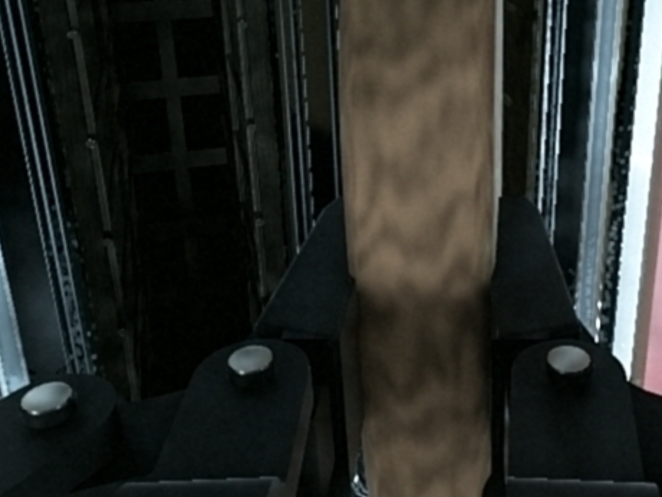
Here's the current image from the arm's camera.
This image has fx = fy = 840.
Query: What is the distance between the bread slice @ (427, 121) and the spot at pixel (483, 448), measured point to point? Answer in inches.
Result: 1.9 in
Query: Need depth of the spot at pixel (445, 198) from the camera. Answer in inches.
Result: 3.9 in
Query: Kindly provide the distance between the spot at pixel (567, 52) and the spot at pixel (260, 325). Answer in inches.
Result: 3.0 in
